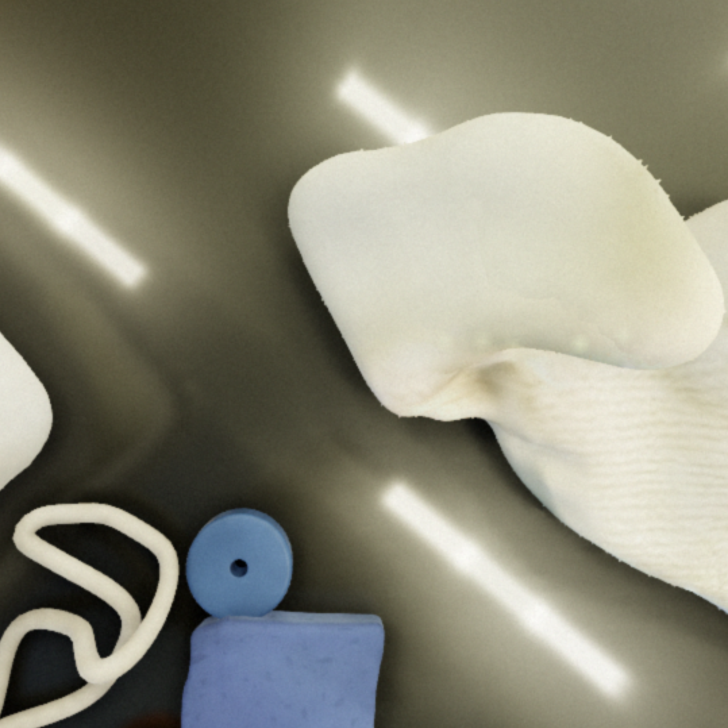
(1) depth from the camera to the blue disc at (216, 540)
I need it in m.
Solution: 0.157 m.
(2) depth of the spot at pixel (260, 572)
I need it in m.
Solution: 0.158 m.
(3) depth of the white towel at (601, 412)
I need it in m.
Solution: 0.146 m.
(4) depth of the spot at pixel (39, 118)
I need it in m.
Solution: 0.171 m.
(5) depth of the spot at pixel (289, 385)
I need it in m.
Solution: 0.177 m.
